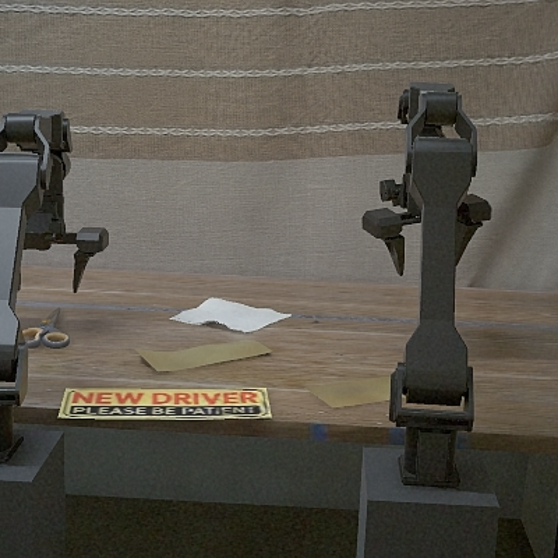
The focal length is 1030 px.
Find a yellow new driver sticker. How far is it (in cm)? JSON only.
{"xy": [87, 403], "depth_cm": 131.5}
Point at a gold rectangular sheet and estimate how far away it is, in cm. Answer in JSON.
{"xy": [184, 356], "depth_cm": 151.4}
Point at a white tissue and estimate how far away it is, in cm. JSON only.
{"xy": [225, 310], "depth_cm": 174.9}
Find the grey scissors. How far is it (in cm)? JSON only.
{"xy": [45, 329], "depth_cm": 157.6}
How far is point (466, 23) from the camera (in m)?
1.883
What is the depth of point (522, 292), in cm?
197.3
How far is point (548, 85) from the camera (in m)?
1.892
